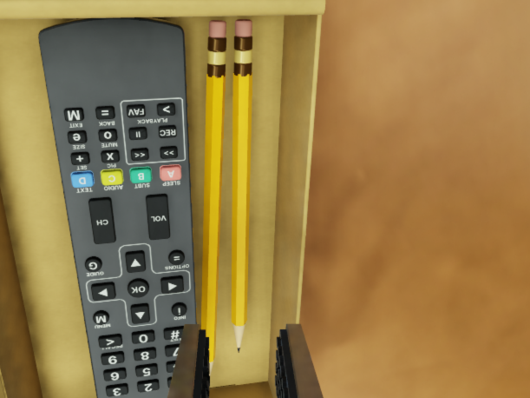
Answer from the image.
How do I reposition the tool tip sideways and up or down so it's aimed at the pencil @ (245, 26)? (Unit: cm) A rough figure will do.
Shift 0 centimeters to the right and 9 centimeters up.
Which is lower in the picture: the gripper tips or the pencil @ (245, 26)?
The gripper tips are lower in the picture.
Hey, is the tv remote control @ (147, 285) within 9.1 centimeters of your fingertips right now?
yes
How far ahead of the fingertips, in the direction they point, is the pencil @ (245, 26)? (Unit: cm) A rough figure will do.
About 7 centimeters.
